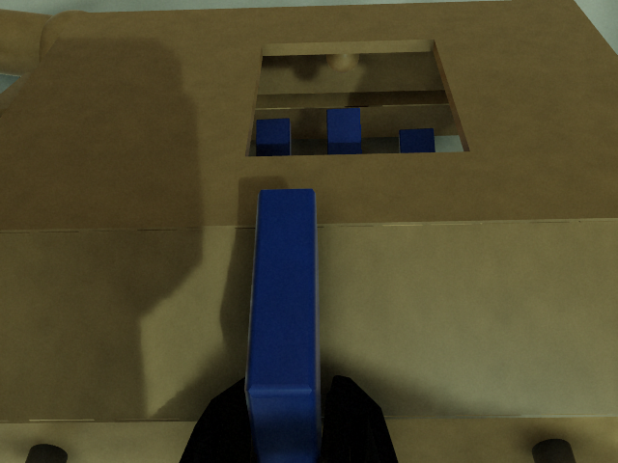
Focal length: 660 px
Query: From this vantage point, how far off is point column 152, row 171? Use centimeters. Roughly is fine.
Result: 11 centimeters
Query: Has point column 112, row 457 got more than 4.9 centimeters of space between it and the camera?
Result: yes
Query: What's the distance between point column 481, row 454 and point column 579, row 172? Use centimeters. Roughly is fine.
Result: 5 centimeters
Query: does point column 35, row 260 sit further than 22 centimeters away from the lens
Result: no
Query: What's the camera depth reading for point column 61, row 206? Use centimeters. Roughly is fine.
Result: 11 centimeters
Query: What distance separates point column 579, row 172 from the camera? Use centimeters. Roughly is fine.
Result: 11 centimeters
